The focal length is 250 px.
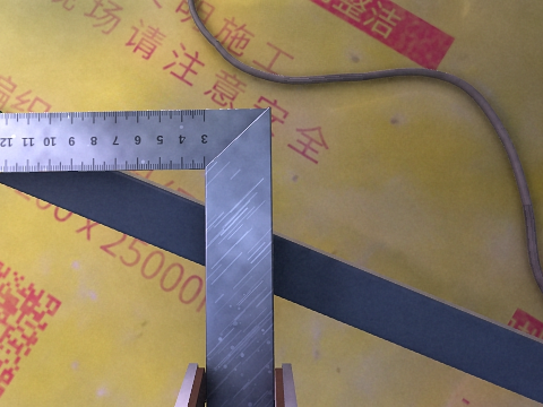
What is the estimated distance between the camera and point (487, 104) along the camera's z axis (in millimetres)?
238

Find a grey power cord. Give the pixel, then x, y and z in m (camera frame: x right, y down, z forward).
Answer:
[232,60], at (-0.038, -0.138, 0.237)

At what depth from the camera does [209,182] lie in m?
0.104

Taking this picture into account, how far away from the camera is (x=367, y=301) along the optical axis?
0.428ft

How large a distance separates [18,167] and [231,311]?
0.115 meters

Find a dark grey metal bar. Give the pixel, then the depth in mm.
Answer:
(444, 323), 132 mm

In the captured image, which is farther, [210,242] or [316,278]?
[316,278]

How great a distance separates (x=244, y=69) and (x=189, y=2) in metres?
0.086

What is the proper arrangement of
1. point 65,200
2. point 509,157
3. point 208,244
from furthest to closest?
1. point 509,157
2. point 65,200
3. point 208,244

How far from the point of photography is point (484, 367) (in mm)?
132

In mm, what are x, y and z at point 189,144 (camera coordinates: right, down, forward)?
(-37, -26, 109)

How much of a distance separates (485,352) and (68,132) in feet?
0.763

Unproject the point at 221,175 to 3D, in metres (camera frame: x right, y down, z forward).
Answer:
(-0.022, -0.012, 0.104)

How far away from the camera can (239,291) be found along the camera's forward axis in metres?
0.103

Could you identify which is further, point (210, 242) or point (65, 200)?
point (65, 200)

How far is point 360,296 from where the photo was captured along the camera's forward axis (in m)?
0.130

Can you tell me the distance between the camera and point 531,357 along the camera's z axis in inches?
5.24

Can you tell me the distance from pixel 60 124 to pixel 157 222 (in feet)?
0.199

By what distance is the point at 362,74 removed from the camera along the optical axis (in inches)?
9.36
